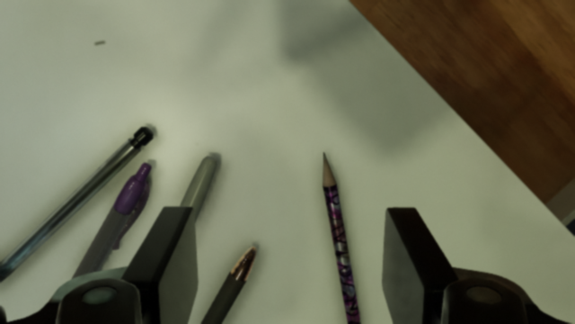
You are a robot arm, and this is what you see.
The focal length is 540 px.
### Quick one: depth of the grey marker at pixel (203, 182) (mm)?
290

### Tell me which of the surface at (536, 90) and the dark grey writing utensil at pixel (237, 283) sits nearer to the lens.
dark grey writing utensil at pixel (237, 283)

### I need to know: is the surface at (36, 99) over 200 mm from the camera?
yes

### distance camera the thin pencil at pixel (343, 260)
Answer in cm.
30.6

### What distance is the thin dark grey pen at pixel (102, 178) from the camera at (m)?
0.291

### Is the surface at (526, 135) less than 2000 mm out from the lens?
yes

